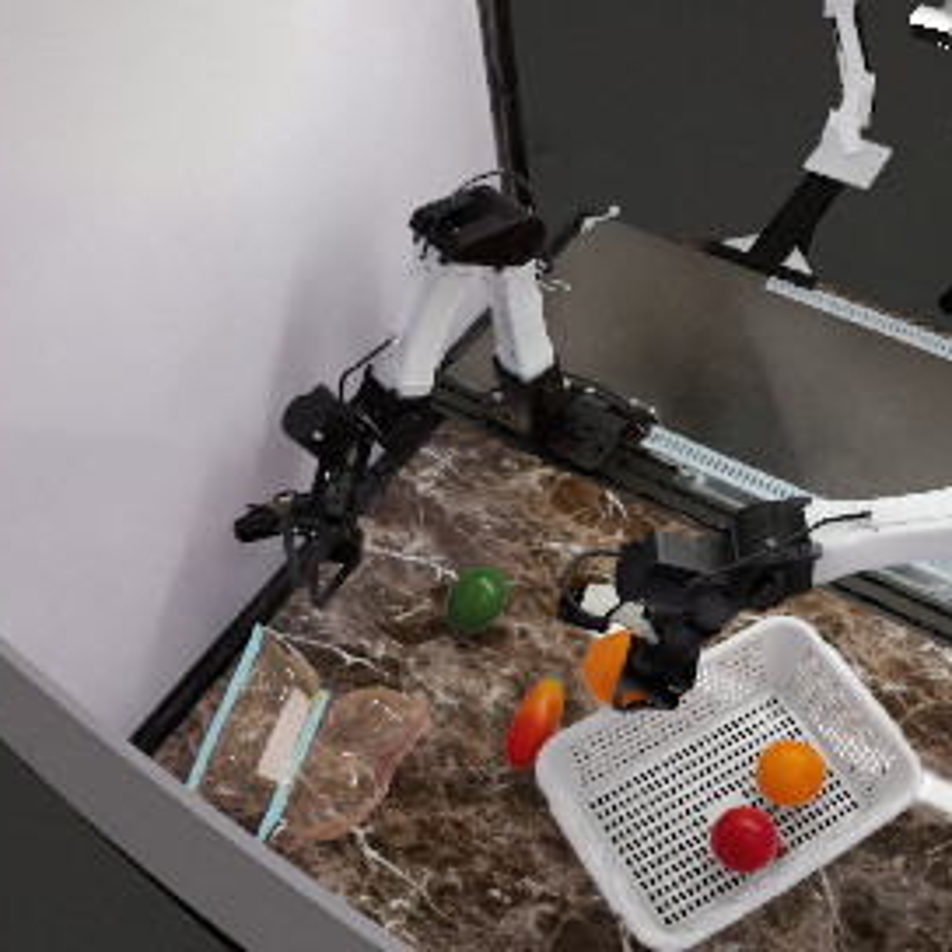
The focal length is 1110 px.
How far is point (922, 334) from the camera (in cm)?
160.6
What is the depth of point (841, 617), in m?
1.322
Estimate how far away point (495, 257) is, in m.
1.198
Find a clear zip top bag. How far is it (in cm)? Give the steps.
Location: (351, 764)
Endpoints: (217, 712), (387, 788)
Size in pixels = sqrt((387 - 217)^2 + (788 - 712)^2) = 186 px
Actual size: about 20.5 cm
Distance from the camera = focal length * actual size / size in pixels = 1110 * 20.5 / 186 = 122.3 cm
